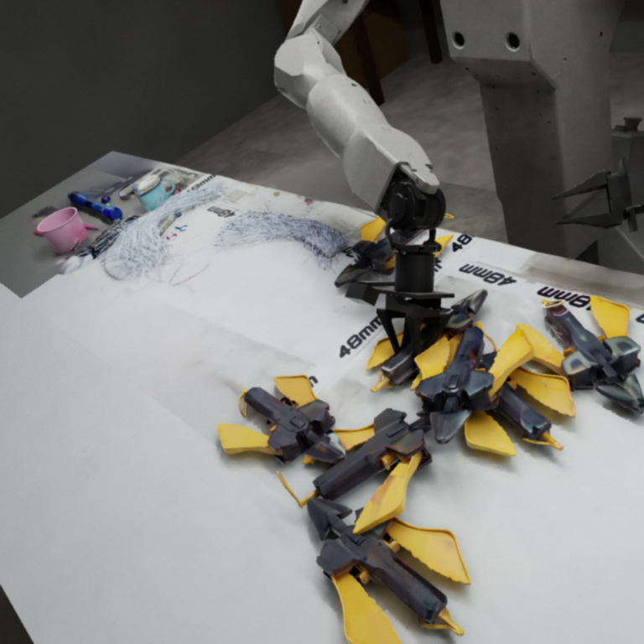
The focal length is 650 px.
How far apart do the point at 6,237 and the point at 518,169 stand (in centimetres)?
143.3

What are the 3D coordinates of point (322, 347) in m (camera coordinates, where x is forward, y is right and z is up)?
(1.058, 0.001, -0.042)

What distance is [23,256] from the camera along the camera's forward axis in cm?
173.1

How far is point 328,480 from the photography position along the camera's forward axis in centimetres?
80.1

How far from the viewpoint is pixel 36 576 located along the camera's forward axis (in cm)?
87.6

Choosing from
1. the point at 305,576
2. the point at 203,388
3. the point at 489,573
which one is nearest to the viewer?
the point at 489,573

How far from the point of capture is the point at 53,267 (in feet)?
5.303

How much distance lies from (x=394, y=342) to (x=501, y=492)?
0.920ft

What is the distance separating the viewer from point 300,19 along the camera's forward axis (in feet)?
3.854

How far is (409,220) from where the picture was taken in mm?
884

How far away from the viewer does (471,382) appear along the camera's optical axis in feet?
2.606

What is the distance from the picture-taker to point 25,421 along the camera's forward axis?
1156 mm

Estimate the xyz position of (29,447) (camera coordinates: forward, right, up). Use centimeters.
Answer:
(109.5, -49.6, -21.3)

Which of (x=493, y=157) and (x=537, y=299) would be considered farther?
(x=493, y=157)

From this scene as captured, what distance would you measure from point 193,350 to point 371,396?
0.380m

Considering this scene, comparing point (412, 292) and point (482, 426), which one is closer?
point (482, 426)

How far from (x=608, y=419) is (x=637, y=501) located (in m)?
0.116

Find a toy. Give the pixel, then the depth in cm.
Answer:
(464,382), 80.0 cm
